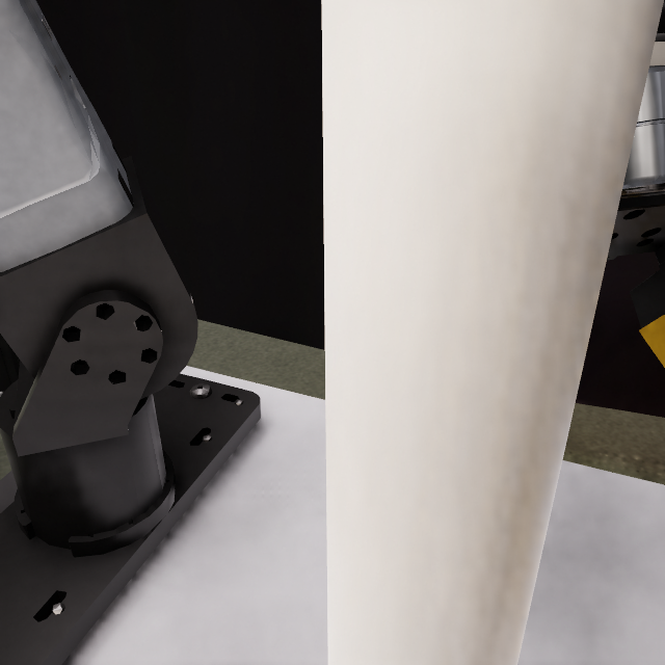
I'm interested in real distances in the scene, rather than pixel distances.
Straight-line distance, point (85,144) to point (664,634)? 28.3 cm
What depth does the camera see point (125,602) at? 29.6 cm
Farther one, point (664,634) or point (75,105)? point (664,634)
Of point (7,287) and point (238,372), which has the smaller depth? point (7,287)
